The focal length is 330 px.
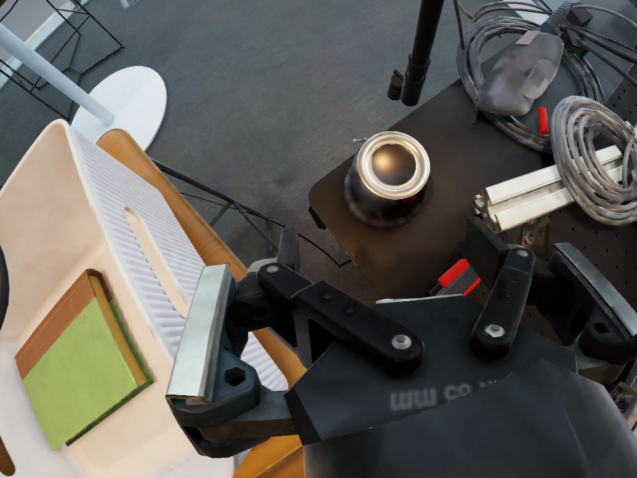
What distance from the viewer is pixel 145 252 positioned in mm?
334

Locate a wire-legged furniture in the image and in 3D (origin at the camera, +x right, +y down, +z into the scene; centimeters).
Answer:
(114, 38), at (-101.5, -99.7, 120.6)

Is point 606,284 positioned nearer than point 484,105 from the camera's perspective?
Yes

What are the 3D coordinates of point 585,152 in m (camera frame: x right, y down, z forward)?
(0.244, -0.079, 0.225)

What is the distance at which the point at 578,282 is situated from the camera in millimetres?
94

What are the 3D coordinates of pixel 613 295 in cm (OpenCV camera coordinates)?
(9.9, 1.9, 7.8)

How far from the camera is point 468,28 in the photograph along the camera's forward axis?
316 mm

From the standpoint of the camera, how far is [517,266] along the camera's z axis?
107 mm

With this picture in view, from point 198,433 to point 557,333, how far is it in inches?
5.26

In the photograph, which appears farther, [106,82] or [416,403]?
[106,82]

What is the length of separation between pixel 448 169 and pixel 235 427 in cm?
30.1

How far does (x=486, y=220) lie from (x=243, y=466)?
332 millimetres

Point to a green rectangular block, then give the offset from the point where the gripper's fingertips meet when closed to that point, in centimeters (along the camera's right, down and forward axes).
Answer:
(88, 328), offset (-28.5, 10.5, 12.0)

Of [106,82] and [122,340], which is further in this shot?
[106,82]

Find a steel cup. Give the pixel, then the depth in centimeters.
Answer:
(400, 165), 24.0 centimeters

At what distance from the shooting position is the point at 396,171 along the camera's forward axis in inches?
9.42

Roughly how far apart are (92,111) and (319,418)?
1.495 m

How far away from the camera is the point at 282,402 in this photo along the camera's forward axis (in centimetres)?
7.6

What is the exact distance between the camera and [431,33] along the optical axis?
0.213m

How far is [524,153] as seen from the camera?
0.300 metres
